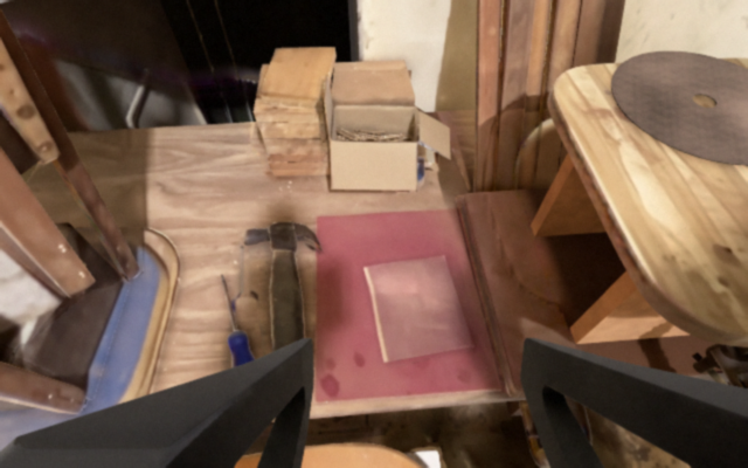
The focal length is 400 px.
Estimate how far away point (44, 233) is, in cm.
31.4
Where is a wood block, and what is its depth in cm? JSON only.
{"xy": [291, 70], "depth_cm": 61.3}
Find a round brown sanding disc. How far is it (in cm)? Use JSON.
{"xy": [656, 85], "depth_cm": 42.3}
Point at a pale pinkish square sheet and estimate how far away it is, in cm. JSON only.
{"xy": [406, 289], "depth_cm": 54.7}
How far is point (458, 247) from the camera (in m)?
0.590
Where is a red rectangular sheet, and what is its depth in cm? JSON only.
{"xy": [339, 373], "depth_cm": 48.4}
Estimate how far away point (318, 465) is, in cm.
42.2
